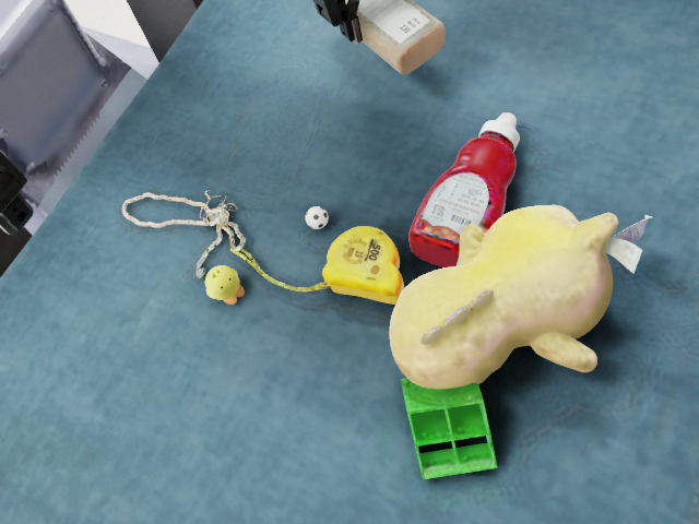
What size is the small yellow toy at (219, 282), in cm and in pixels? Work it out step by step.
True size: about 4.1 cm
Edge pixels: (205, 277), (244, 291)
Size in pixels = sqrt((244 - 205)^2 + (291 - 277)^2) = 41 px
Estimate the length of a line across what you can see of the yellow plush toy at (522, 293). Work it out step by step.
True size: about 18.5 cm
Edge pixels: (393, 309), (612, 282)
Size in pixels = sqrt((612 - 393)^2 + (309 - 282)^2) = 221 px
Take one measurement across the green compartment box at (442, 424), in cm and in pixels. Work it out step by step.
True size: about 6.8 cm
Edge pixels: (411, 431), (486, 415)
Size in pixels = sqrt((486 - 411)^2 + (431 - 415)^2) = 77 px
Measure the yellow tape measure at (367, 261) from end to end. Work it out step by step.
True size: about 7.0 cm
Edge pixels: (327, 254), (398, 268)
Size in pixels = sqrt((398 - 327)^2 + (268 - 254)^2) = 72 px
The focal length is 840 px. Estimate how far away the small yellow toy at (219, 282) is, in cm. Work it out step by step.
Depth = focal length * true size / size in pixels = 840 * 4.1 / 41 = 84.0 cm
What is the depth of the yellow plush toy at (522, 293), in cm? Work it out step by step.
Depth = focal length * true size / size in pixels = 840 * 18.5 / 221 = 70.3 cm
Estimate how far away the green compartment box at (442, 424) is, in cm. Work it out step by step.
Depth = focal length * true size / size in pixels = 840 * 6.8 / 77 = 74.2 cm
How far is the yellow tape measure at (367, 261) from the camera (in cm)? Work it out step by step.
Depth = focal length * true size / size in pixels = 840 * 7.0 / 72 = 81.7 cm
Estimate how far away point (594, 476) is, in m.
0.70
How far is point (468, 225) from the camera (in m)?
0.76
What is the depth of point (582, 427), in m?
0.72
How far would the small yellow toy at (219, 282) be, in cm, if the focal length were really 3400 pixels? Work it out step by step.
Depth = focal length * true size / size in pixels = 3400 * 4.1 / 41 = 340.0 cm
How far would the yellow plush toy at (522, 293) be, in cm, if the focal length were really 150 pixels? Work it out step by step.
Depth = focal length * true size / size in pixels = 150 * 18.5 / 221 = 12.6 cm
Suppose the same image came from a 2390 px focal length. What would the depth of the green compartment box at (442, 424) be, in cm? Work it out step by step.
Depth = focal length * true size / size in pixels = 2390 * 6.8 / 77 = 211.1 cm
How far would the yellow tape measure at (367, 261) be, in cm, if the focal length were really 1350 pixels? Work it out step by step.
Depth = focal length * true size / size in pixels = 1350 * 7.0 / 72 = 131.2 cm
